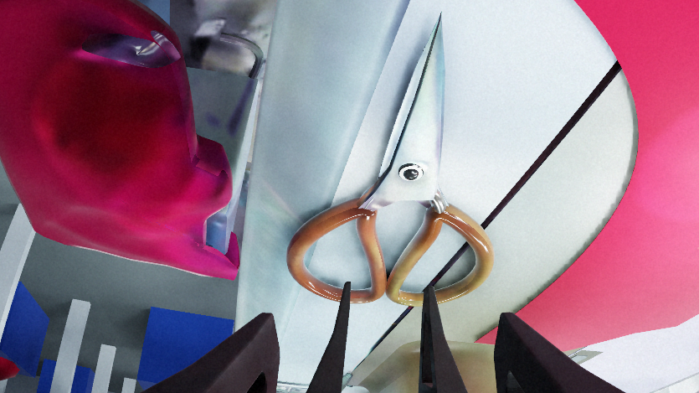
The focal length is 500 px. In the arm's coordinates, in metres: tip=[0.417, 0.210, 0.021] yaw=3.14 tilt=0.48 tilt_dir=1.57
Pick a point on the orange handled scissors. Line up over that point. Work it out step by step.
Orange handled scissors: at (423, 142)
Spot straight below the gripper: (386, 63)
Offset right in the image: about 0.013 m
Offset up in the image: about -0.033 m
Image right, in the arm's axes = (cos(yaw), sin(yaw)) = (cos(3.14), sin(3.14)) = (-1.000, 0.002)
Image up, in the arm's axes = (-sin(yaw), cos(yaw)) = (-0.002, -1.000)
Move = offset right * image right + offset up * image up = 0.013 * (-1.000, 0.002) + (-0.033) * (-0.002, -1.000) = (-0.013, 0.033) m
Target = tip + move = (0.417, 0.210) + (-0.013, 0.033) = (0.404, 0.243) m
Length of the move = sqrt((-0.013)^2 + 0.033^2) = 0.035 m
Lined up already (within 0.02 m)? 0.035 >= 0.02, so no
